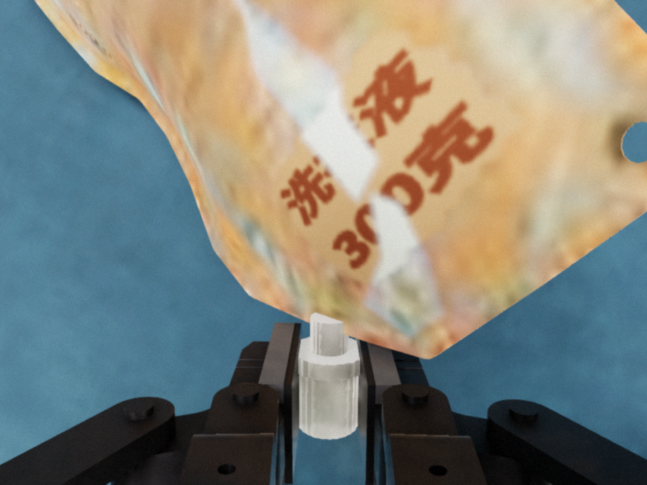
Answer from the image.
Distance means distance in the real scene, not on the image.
(1) How far does the point at 558,450 sit from the point at 428,480?
Solution: 28 mm
(2) I want to know how far the point at 342,292 is from the camera.
Solution: 139 mm
(3) Which lies at a shorter distance from the camera: the point at 327,315 or the point at 56,59?
Solution: the point at 327,315
(4) Kindly provide the distance between the point at 404,286 and the point at 56,59.
Solution: 151 mm
